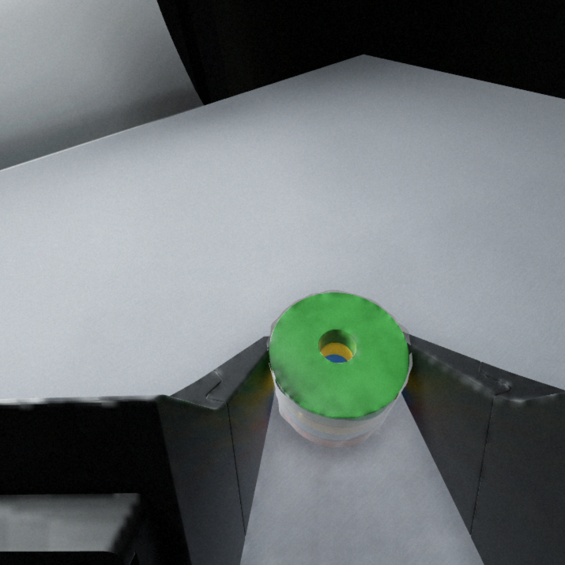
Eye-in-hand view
The camera is separated from the surface at x=298, y=220 by 218 millimeters.
A string stretched from the surface at x=359, y=555 to the surface at x=500, y=176 would measure 271 millimeters.
From where the picture was taken, the surface at x=427, y=89 is about 368 millimeters away.
The distance of the surface at x=196, y=69 from the surface at x=427, y=89 is about 312 millimeters.
From the lens, the surface at x=463, y=294 is about 164 millimeters away.
The surface at x=158, y=253 appears at a camera distance of 206 millimeters.
